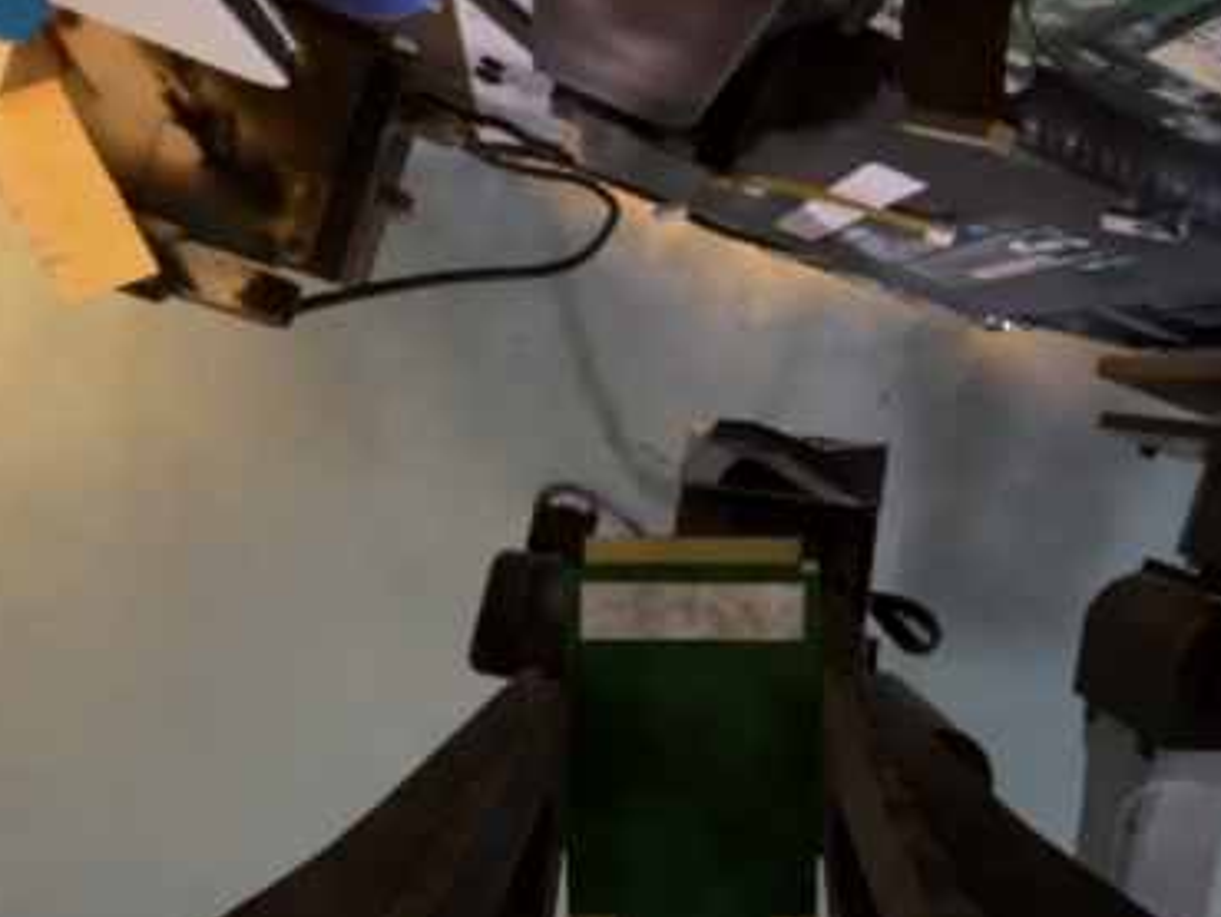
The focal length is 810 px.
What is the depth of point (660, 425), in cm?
47.5
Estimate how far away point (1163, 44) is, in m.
0.128
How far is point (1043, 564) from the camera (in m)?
0.549
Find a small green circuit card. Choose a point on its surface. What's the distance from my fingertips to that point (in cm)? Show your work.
Where the fingertips would meet: pixel (694, 712), depth ≈ 9.5 cm
Small green circuit card: pixel (732, 868), depth ≈ 9.6 cm
Ahead = object depth - fingertip depth = 9.6 - 9.5 = 0.1 cm
Right of the fingertips ≈ 0.5 cm
Down from the fingertips ≈ 2.0 cm
Straight-line distance = √(ahead² + right² + down²) = √(0.1² + 0.5² + 2.0²) = 2.1 cm
